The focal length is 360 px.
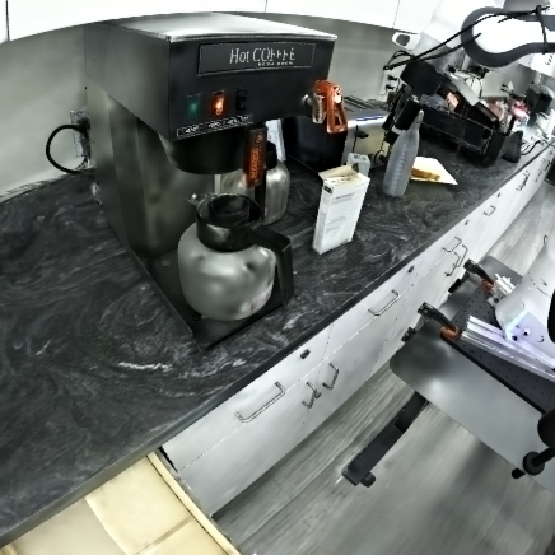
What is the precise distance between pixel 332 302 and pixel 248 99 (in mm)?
404

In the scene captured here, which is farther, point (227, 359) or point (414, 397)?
point (414, 397)

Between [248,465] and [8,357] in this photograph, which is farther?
[248,465]

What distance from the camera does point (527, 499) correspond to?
105.9 cm

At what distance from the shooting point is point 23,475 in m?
0.370

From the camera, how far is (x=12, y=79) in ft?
1.684

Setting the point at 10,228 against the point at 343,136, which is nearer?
the point at 10,228

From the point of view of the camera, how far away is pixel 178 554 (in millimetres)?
405

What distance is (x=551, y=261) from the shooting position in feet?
1.883

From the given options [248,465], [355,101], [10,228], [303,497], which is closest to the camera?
[10,228]

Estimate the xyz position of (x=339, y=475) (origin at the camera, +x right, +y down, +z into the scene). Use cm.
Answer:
(21.1, 74.1, 119.9)

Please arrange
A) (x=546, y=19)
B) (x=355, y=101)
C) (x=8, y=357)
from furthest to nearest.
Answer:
(x=355, y=101) > (x=8, y=357) > (x=546, y=19)

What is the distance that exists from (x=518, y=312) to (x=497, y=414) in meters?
0.229

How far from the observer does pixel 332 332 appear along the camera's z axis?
740mm

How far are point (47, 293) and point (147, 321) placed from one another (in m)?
0.231

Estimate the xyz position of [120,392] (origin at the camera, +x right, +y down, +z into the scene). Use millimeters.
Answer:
(-239, 170, 491)

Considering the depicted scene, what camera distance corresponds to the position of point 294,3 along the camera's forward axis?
50.7 centimetres

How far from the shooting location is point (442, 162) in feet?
4.029

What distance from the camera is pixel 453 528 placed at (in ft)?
3.331

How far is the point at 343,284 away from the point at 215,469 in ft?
1.643

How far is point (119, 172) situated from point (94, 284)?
222 mm

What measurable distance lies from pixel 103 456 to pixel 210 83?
18.67 inches

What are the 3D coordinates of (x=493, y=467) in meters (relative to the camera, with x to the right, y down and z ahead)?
(0.886, 0.822, 1.189)
